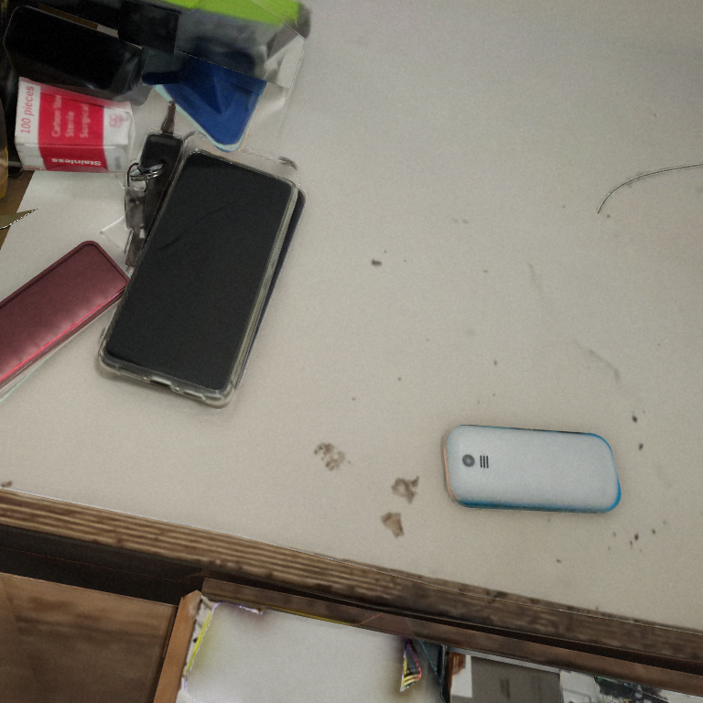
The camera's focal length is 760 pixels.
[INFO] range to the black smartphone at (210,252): 21 in
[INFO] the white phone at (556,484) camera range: 20 in
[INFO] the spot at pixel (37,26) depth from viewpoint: 20 in
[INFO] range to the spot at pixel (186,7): 20 in
